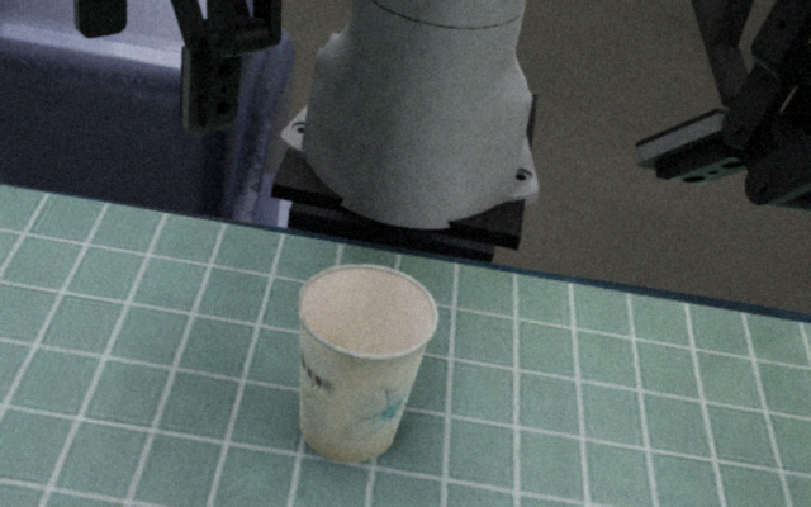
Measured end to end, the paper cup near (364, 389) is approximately 4.0 inches.
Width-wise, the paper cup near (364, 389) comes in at 2.4 inches.
